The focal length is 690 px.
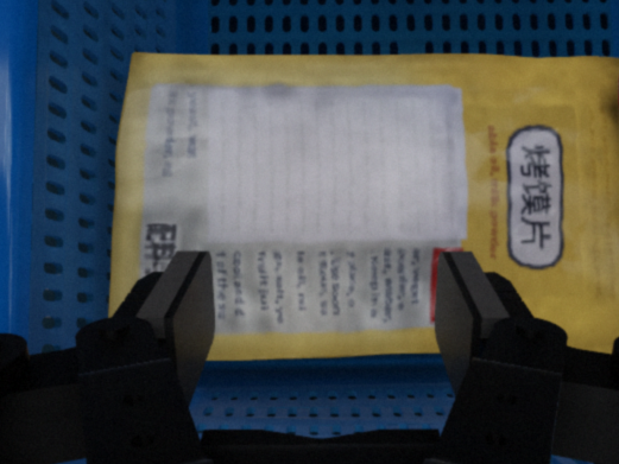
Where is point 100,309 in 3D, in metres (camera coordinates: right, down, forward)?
(-0.066, 0.025, 0.221)

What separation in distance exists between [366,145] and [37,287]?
0.105m

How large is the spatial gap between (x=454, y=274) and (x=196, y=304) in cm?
5.3

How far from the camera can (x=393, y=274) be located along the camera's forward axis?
0.213 meters

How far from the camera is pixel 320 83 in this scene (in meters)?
0.223

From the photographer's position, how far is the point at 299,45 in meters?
0.295

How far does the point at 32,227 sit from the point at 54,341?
3.3 centimetres

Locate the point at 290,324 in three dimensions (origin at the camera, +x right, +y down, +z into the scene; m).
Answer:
(-0.006, 0.029, 0.212)

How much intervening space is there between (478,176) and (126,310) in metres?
0.126

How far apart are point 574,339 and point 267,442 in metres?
0.151

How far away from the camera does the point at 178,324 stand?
0.126 meters

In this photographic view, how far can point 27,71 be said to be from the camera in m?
0.193

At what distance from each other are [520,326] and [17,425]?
0.264 feet

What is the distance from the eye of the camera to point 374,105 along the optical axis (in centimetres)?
22.1

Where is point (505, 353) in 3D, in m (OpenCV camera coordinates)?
(0.030, 0.019, 0.105)

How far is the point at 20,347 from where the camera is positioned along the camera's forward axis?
0.110 meters

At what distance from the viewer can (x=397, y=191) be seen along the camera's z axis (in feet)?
0.712

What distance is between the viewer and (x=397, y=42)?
29.4cm
